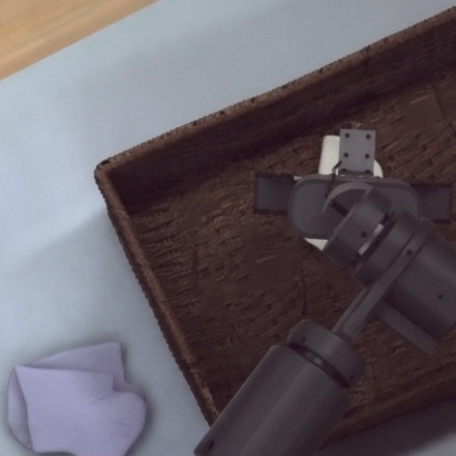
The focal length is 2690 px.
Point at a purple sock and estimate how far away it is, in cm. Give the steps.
Pixel: (36, 406)
Edges: (7, 415), (144, 424)
Size in pixels = sqrt((144 - 7)^2 + (424 - 415)^2) = 137 px
True size: about 11.2 cm
Depth = focal length * true size / size in pixels = 2690 * 11.2 / 137 = 219.9 cm
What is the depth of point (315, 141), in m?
2.212
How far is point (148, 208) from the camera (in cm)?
221.0
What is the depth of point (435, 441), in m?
2.172
